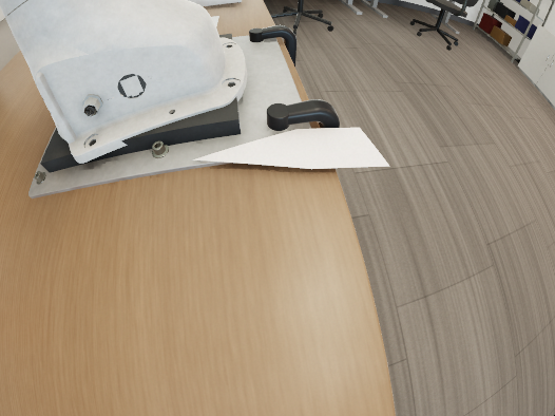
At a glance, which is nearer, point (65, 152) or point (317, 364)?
point (317, 364)

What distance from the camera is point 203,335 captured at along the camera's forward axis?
0.128m

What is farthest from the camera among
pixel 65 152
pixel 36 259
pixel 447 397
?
pixel 447 397

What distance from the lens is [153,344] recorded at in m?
0.123

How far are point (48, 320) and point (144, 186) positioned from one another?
0.138 metres

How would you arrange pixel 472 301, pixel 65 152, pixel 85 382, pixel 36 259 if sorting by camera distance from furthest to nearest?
pixel 472 301, pixel 65 152, pixel 36 259, pixel 85 382

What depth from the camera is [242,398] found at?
0.365 feet

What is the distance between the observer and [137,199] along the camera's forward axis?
16.8cm

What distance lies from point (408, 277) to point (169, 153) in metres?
0.960

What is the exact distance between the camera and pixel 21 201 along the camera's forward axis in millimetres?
164

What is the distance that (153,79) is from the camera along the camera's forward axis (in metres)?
0.157

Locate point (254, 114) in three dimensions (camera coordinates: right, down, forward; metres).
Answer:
(-0.019, -0.079, 0.201)

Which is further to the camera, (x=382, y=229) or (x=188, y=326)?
(x=382, y=229)

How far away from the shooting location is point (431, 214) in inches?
38.69

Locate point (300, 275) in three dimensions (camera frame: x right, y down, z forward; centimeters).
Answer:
(1.4, 4.0, 14.6)

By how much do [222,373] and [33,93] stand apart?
0.538 metres

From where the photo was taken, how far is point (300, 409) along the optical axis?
0.356 feet

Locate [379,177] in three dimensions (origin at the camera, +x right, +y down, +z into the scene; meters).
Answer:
(0.466, -0.132, 1.069)

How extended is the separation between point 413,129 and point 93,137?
146.2cm

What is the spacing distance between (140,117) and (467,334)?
4.009ft

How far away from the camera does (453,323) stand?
760 millimetres

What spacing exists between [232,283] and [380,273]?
2.836ft
